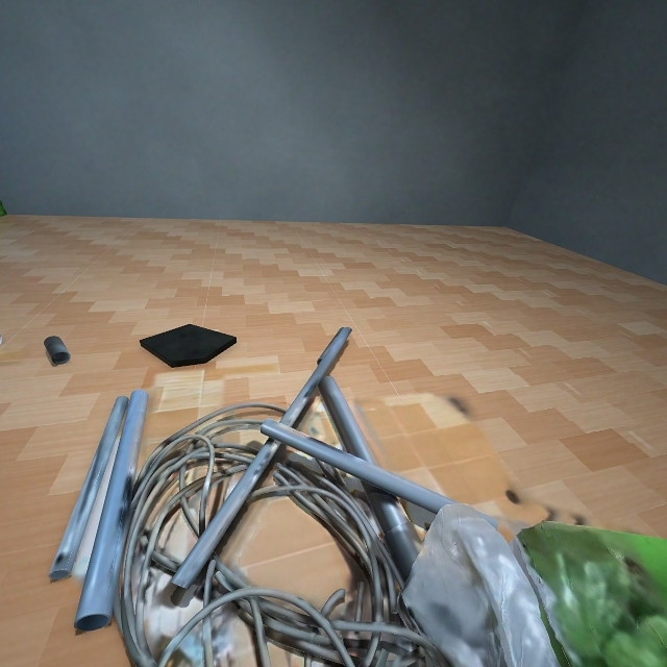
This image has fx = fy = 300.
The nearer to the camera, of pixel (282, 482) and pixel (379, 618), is pixel (379, 618).
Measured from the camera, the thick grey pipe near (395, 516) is 43.8 cm away.
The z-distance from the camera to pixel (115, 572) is 37.1 cm.
